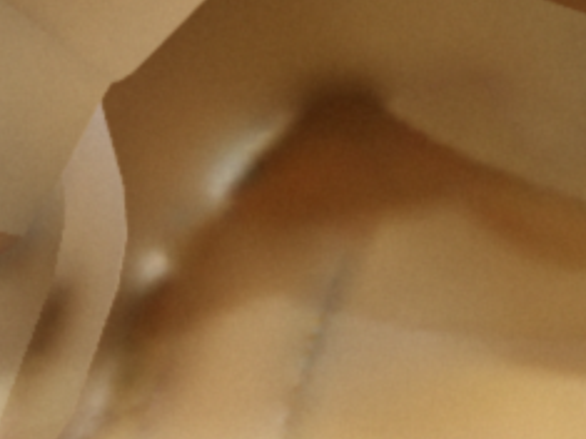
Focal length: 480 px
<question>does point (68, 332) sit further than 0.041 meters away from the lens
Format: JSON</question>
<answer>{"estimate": true}</answer>
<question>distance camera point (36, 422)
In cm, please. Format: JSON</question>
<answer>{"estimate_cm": 8.9}</answer>
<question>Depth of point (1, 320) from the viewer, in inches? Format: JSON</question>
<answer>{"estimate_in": 3.3}</answer>
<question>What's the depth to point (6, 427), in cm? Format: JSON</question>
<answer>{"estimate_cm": 8.4}</answer>
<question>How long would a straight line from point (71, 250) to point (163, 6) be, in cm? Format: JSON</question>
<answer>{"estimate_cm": 4.0}</answer>
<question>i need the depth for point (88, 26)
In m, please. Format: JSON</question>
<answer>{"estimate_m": 0.078}</answer>
